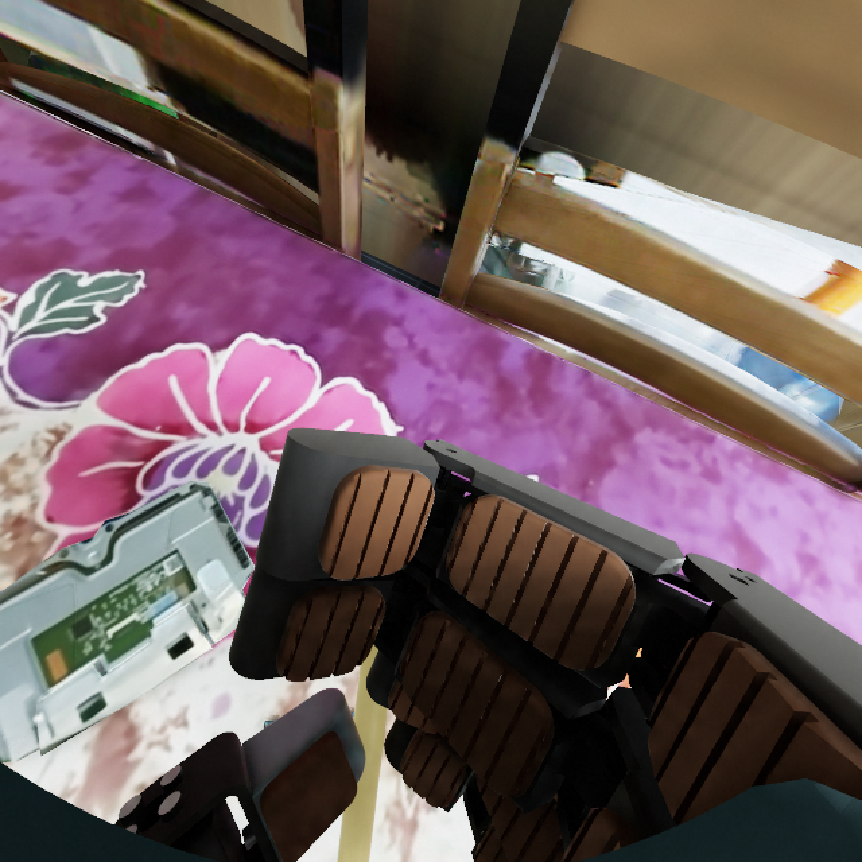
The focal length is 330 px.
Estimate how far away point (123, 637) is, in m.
0.158
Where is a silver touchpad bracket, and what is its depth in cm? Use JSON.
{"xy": [112, 653], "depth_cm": 15.5}
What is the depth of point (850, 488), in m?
0.301
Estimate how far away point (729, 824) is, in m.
0.010
